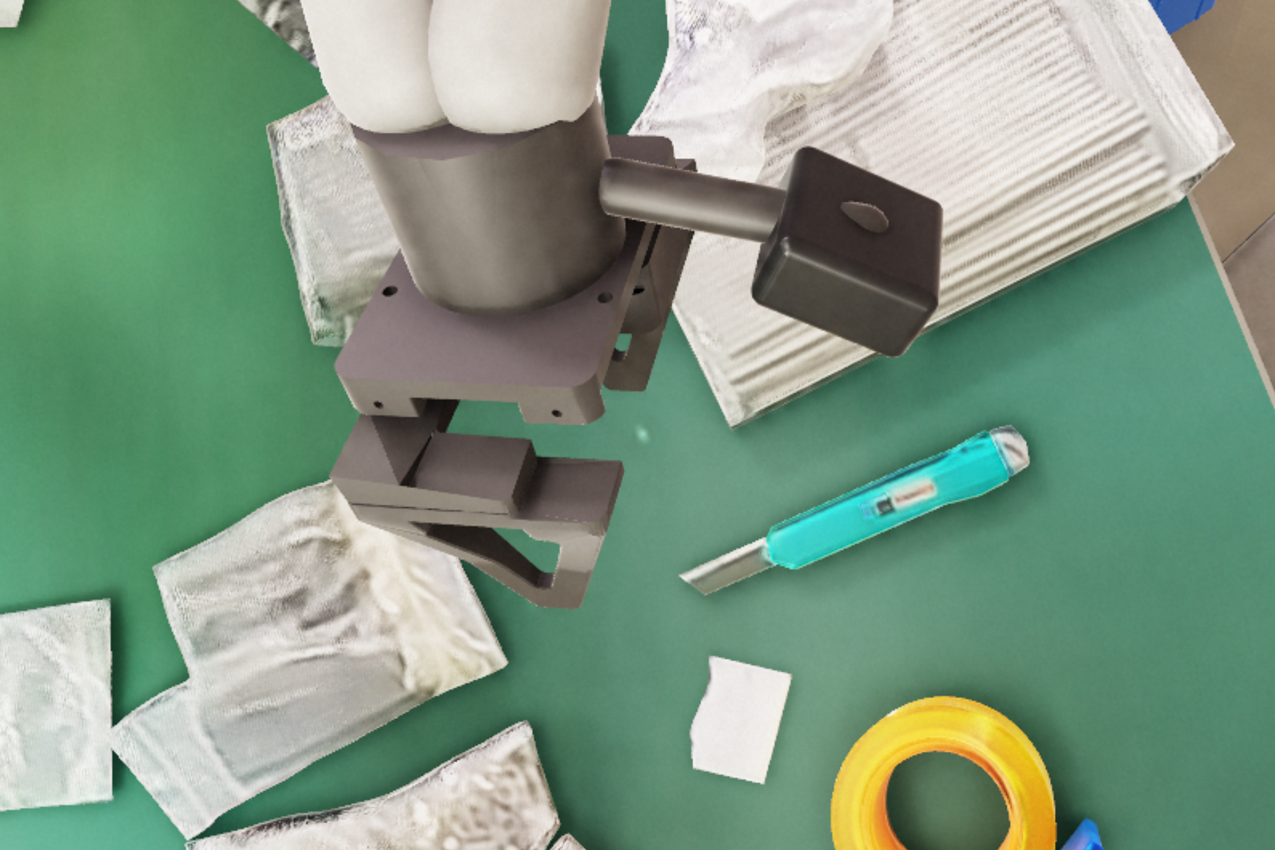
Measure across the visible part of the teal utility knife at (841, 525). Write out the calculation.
Actual size: about 17.8 cm
Opposite edges: (699, 590), (1000, 455)
Size in pixels = sqrt((1000 - 699)^2 + (590 - 455)^2) = 330 px
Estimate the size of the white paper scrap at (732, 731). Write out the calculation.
Actual size: about 6.0 cm
Opposite edges: (722, 774), (750, 665)
Size in pixels = sqrt((750 - 722)^2 + (774 - 665)^2) = 113 px
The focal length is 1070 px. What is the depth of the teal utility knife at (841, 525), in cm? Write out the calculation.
Distance = focal length * actual size / size in pixels = 1070 * 17.8 / 330 = 57.7 cm
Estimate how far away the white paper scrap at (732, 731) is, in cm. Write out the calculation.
Distance = focal length * actual size / size in pixels = 1070 * 6.0 / 113 = 56.8 cm
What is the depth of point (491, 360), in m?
0.252
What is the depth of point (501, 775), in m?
0.582
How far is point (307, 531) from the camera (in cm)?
64.2
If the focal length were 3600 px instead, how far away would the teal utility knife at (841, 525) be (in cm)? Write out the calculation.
Distance = focal length * actual size / size in pixels = 3600 * 17.8 / 330 = 194.2 cm
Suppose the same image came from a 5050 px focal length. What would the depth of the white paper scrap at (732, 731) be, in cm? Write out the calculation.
Distance = focal length * actual size / size in pixels = 5050 * 6.0 / 113 = 268.1 cm
